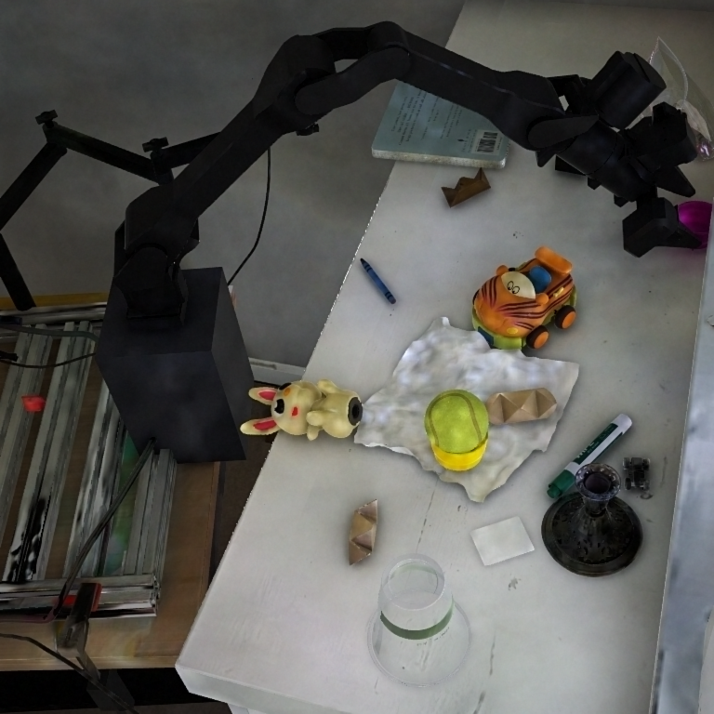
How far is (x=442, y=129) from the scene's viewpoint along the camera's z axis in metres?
1.391

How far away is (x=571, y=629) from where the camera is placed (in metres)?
0.924

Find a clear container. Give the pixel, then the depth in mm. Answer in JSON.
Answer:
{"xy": [430, 628], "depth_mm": 856}

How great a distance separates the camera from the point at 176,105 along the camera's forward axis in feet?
6.516

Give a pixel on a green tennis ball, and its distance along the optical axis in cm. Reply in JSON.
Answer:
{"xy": [460, 433], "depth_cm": 98.2}

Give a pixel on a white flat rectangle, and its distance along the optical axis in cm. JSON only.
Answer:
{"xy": [501, 544], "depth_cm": 98.5}

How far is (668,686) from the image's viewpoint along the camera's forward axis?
80.8 cm

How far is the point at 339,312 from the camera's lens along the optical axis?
1210 mm

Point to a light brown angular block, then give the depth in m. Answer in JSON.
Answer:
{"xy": [502, 403], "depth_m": 1.067}

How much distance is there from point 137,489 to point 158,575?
0.398 feet

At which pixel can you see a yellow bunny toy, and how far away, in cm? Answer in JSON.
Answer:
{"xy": [334, 411], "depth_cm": 105.4}

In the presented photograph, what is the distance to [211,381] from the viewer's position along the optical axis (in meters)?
1.238

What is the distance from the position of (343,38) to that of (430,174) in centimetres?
34.6

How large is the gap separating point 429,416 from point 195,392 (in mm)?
370

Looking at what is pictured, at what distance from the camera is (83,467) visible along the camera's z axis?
1.383 meters

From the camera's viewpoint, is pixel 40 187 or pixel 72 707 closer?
pixel 72 707

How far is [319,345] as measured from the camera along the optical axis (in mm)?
1180

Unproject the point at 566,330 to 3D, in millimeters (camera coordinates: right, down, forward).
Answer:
(236, -30, 1155)

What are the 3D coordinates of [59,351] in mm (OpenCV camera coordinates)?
(-430, -7, 1480)

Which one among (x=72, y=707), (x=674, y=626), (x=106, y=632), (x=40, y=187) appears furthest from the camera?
(x=40, y=187)

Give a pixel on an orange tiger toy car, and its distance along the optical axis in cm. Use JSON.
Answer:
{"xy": [522, 317], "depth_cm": 110.9}

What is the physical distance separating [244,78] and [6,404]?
2.605 feet

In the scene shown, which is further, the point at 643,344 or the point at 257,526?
the point at 643,344
